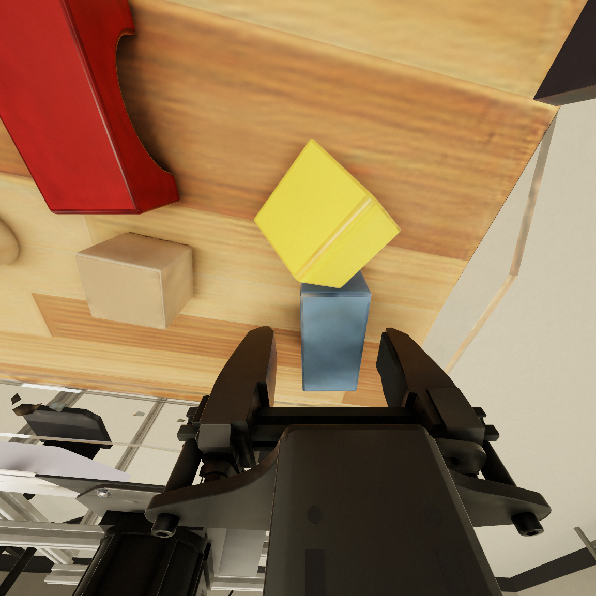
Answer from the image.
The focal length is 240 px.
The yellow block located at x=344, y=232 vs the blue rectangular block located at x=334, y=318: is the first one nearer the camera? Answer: yes
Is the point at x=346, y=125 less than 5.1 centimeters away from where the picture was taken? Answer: no
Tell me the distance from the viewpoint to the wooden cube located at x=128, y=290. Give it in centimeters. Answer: 9.7 centimeters
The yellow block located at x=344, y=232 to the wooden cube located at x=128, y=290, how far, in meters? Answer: 0.087 meters
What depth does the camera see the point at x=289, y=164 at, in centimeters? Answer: 9.7 centimeters
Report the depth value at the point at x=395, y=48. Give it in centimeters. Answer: 7.7 centimeters
